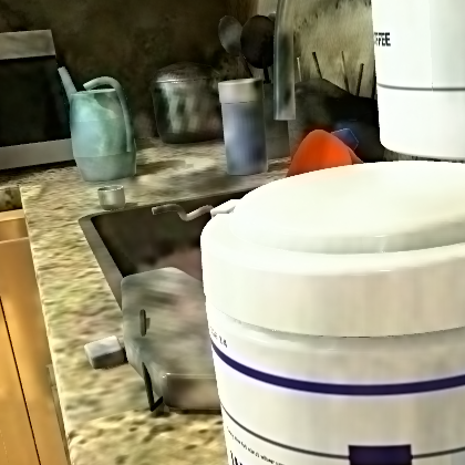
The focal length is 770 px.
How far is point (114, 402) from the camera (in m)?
0.590
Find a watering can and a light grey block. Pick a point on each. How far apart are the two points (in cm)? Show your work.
Watering can: pixel (106, 126), depth ≈ 146.0 cm
Light grey block: pixel (112, 348), depth ≈ 66.0 cm
Offset in the image plane ≈ 43.7 cm
Depth offset = 146.0 − 66.0 = 80.0 cm
Straight-line distance = √(offset in the image plane² + depth offset²) = √(43.7² + 80.0²) = 91.2 cm
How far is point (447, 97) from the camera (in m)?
0.326
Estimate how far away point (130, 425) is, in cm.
55.2
